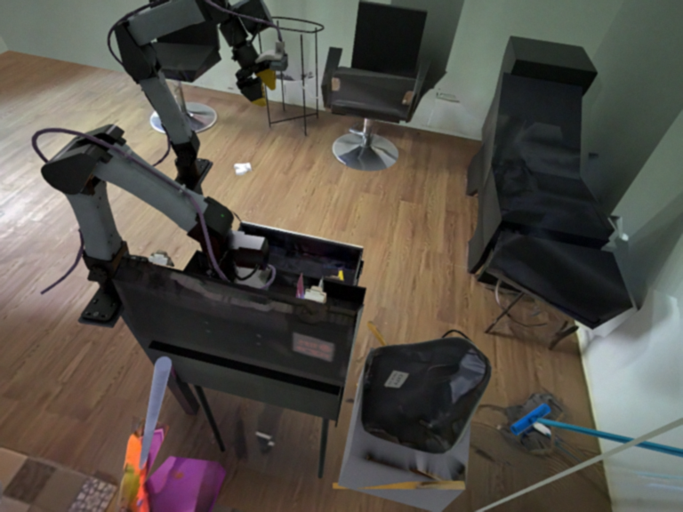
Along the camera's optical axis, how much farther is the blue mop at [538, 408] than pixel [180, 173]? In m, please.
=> 0.412 m
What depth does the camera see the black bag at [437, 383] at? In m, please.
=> 1.102 m
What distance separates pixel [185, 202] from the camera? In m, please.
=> 0.683 m
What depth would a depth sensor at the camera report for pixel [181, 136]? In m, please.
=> 1.102 m
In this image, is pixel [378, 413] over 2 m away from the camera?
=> no
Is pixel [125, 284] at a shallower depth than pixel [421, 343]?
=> yes
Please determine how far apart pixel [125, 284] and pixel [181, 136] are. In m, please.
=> 0.597 m
